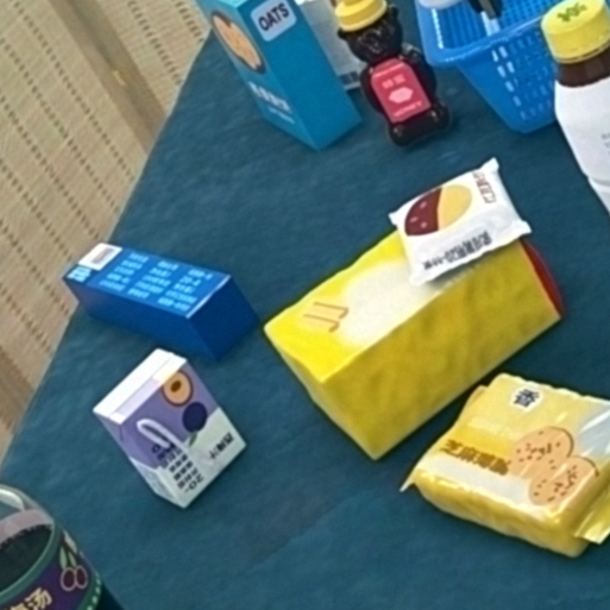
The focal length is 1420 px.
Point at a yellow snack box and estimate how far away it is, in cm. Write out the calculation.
Position in the image: (373, 376)
Endpoints: (312, 398), (524, 240)
Size in the image = sqrt((524 - 312)^2 + (398 - 240)^2) = 264 px
Real size: about 17.6 cm
Distance from the camera = focal length * real size / size in the image = 1420 * 17.6 / 264 = 94.7 cm
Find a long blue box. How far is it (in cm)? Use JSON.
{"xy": [171, 318], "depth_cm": 110.9}
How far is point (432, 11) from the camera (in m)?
1.186
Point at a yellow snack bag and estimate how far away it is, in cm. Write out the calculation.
Position in the image: (576, 444)
Endpoints: (518, 537), (572, 392)
Size in the image = sqrt((572 - 518)^2 + (537 - 392)^2) = 155 px
Real size: about 9.3 cm
Distance from the camera = focal length * real size / size in the image = 1420 * 9.3 / 155 = 85.2 cm
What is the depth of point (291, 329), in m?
0.941
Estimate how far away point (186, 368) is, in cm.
95.9
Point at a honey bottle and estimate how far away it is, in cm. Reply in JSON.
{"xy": [401, 100], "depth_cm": 121.9}
